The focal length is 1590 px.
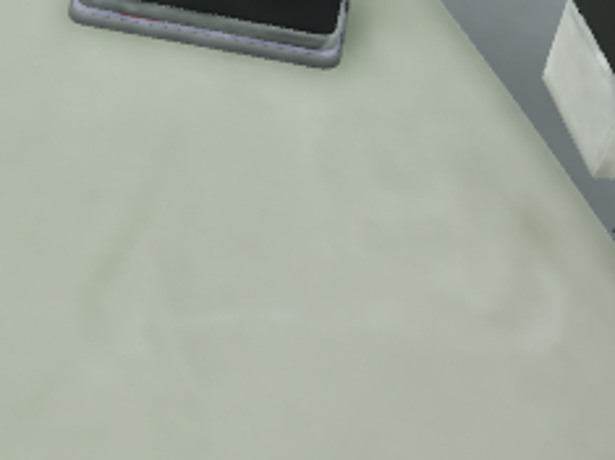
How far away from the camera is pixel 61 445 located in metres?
0.69

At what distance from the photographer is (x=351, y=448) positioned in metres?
0.72

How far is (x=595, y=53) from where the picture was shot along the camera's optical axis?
0.929 ft

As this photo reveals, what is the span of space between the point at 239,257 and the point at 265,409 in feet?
0.33

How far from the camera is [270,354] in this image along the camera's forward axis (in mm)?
755

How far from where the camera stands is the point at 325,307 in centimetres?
78.5

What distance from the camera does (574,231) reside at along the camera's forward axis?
859mm

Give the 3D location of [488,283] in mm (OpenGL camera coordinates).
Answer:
(93, -28, -816)

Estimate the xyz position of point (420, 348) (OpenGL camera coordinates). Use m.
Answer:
(0.055, -0.058, -0.773)

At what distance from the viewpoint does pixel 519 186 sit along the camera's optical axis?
2.887 ft

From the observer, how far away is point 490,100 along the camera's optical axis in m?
0.94
